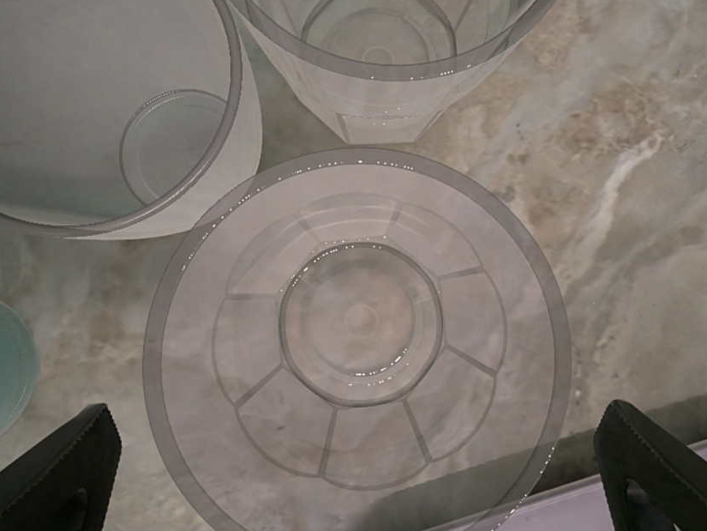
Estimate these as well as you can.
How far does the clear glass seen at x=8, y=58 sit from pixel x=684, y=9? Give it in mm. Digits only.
235
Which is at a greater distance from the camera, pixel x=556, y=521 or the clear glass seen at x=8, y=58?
pixel x=556, y=521
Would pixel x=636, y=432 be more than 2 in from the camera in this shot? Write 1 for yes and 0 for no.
1
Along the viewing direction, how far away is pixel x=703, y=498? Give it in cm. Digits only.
7.3
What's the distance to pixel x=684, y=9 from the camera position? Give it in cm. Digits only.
19.0
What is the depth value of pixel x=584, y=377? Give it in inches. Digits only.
7.4
